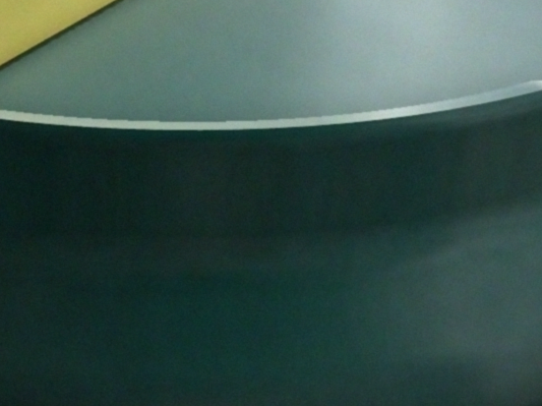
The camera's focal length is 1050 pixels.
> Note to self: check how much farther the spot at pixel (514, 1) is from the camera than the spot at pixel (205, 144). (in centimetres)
2.9
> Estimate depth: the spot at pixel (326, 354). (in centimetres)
4.8
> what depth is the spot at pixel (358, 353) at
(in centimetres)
4.9
